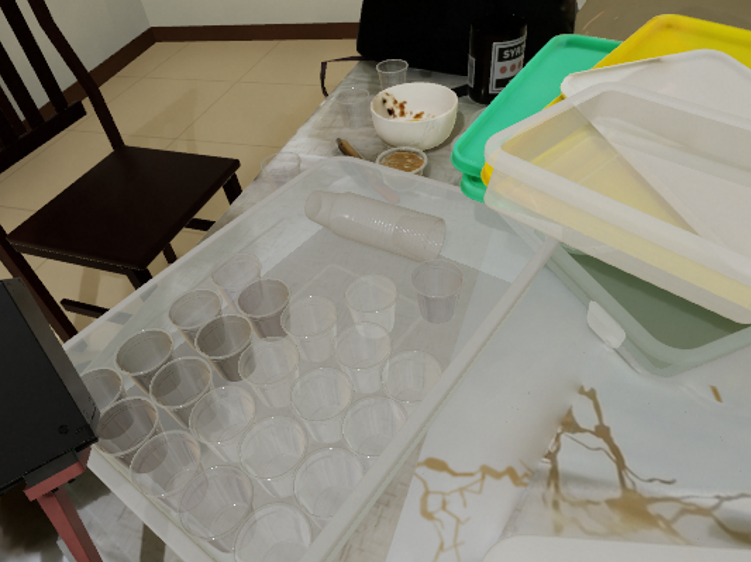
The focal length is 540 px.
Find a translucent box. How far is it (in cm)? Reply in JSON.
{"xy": [709, 247], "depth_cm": 25.9}
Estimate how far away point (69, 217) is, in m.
1.267
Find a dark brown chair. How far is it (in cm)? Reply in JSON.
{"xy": [168, 192], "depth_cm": 130.7}
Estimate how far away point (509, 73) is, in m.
0.683
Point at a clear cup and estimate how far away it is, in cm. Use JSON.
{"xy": [317, 392], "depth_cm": 38.7}
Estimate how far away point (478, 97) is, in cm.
71.3
